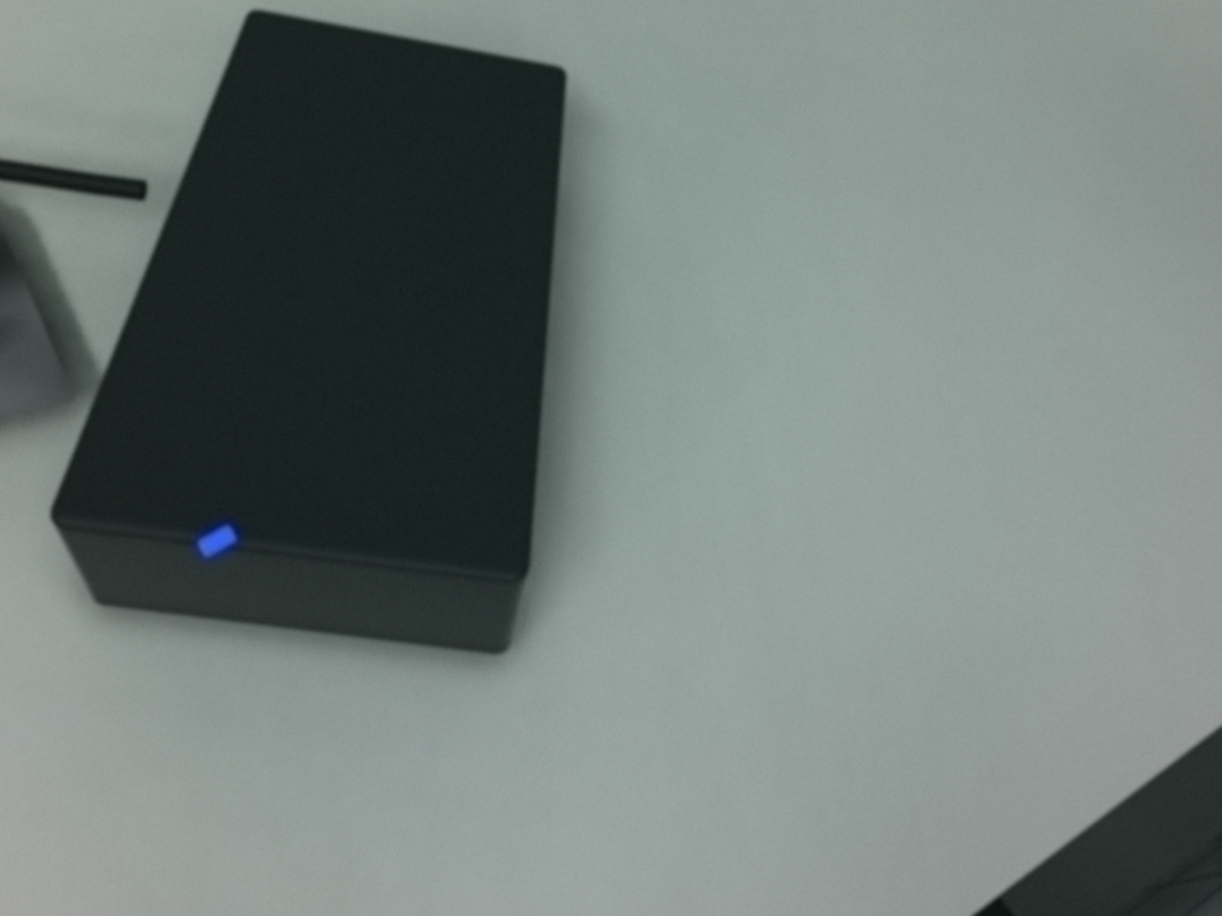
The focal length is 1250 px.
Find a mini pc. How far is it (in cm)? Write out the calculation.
Pixel: (273, 386)
Opposite edges: (131, 301), (546, 353)
Span in pixels = √((546 − 131)² + (353 − 301)²) = 418 px
True span ≈ 11.8 cm
Depth = focal length × true span ÷ span in pixels = 1250 × 11.8 ÷ 418 = 35.3 cm
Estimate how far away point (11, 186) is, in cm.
43.8
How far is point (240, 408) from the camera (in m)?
0.335
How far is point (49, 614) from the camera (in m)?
0.359
